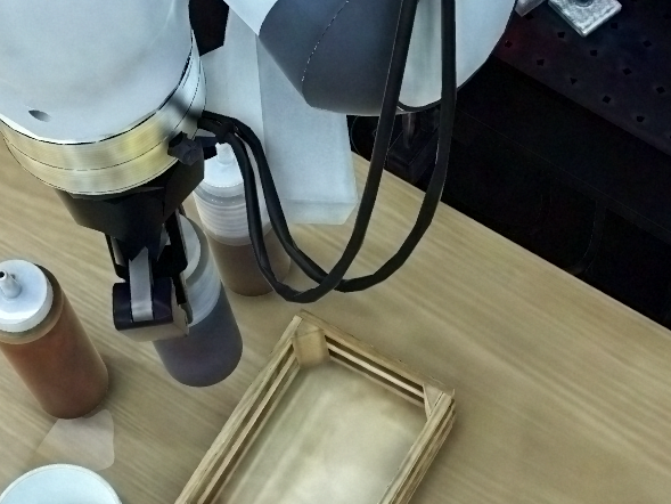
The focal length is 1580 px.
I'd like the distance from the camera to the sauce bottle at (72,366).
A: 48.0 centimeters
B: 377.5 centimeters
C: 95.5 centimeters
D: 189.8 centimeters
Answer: C
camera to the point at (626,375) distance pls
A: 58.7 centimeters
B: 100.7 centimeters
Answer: B
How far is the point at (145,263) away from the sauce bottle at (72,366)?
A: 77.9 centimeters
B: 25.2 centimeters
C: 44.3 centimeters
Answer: B
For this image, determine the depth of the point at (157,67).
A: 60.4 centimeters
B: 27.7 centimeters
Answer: A
